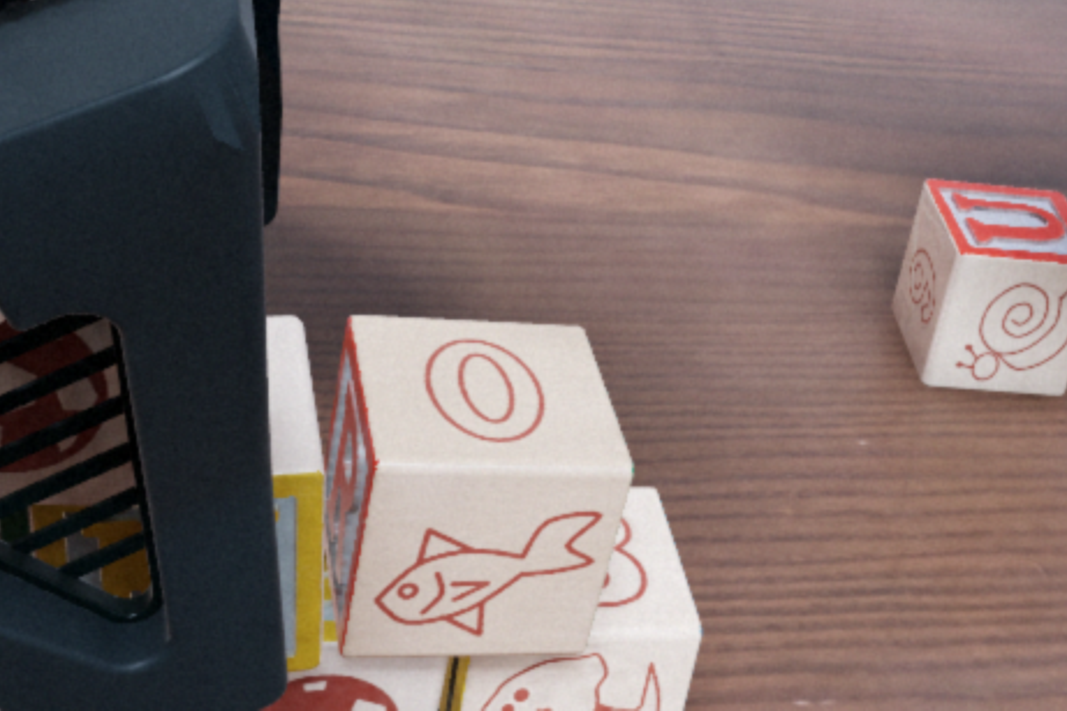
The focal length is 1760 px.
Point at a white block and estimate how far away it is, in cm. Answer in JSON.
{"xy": [438, 492], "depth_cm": 19.3}
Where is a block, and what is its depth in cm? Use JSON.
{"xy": [964, 283], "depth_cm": 32.4}
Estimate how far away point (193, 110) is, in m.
0.110
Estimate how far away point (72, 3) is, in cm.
12.1
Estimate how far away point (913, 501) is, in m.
0.304
